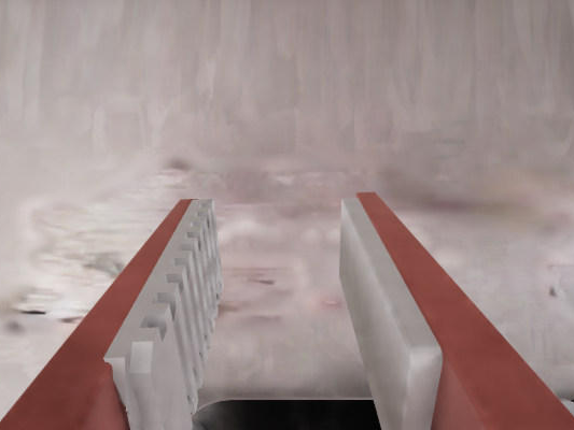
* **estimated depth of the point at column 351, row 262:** 64 millimeters
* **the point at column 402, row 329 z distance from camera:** 38 millimeters
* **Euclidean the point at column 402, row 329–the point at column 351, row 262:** 26 millimeters
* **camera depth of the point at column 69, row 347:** 36 millimeters
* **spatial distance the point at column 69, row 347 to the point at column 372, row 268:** 35 millimeters
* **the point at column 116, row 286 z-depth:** 45 millimeters
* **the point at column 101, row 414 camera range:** 32 millimeters
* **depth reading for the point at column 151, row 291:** 43 millimeters
